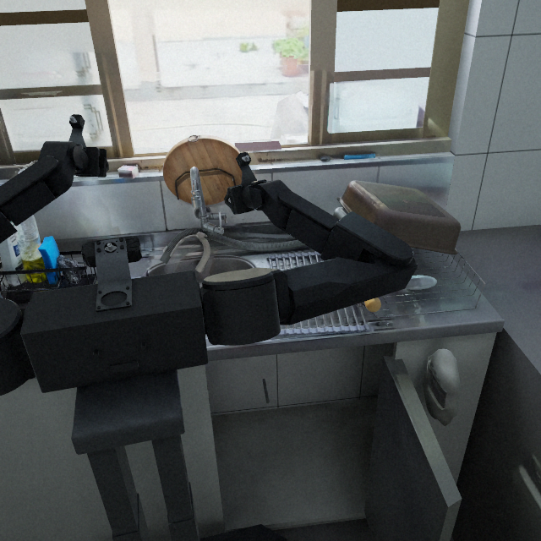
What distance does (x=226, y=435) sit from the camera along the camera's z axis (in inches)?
77.92

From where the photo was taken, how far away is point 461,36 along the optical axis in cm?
148.0

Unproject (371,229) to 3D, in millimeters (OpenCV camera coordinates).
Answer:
(210, -85, 1081)

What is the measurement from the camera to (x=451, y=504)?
978 millimetres

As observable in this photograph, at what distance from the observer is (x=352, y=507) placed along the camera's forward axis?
5.629 feet

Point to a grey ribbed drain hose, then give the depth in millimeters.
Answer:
(262, 247), 1580 millimeters

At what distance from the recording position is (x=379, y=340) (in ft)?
4.13

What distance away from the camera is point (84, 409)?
30.29 inches

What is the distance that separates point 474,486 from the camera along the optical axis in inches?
60.88

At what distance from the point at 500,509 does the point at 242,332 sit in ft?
3.41

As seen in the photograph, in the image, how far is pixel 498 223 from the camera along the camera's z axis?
5.728 ft

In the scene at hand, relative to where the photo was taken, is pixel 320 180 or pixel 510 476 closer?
pixel 510 476

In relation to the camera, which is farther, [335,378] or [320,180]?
[335,378]

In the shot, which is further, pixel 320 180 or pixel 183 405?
pixel 320 180

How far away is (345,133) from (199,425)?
954 millimetres

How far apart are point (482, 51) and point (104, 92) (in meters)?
1.05

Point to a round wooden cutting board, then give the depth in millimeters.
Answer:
(173, 164), 1438 millimeters

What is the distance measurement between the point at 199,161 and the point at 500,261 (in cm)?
94.6

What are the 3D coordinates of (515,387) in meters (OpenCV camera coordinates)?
(0.601, 0.288, 1.276)
